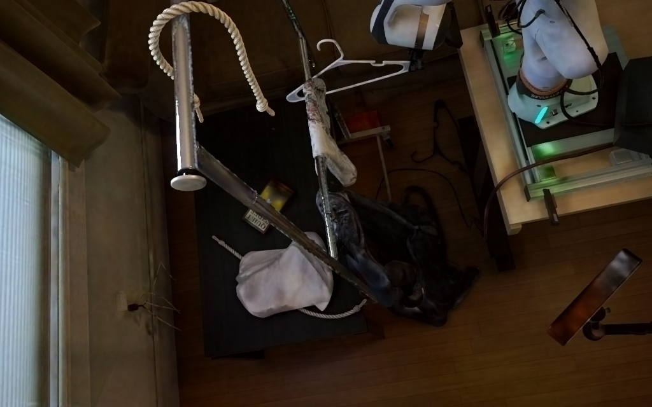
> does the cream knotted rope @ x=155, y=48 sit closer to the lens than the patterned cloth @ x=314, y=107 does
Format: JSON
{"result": true}
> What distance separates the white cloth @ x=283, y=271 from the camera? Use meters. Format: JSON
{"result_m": 1.70}
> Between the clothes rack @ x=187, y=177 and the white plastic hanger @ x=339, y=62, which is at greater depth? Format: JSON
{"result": "white plastic hanger"}
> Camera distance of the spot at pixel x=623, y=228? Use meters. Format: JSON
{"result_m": 1.98}
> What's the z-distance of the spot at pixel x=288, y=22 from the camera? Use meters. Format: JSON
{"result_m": 2.04}
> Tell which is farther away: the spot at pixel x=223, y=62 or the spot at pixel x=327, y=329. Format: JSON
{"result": "spot at pixel x=223, y=62"}
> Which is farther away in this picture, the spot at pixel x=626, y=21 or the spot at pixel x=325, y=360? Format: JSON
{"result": "spot at pixel x=325, y=360"}
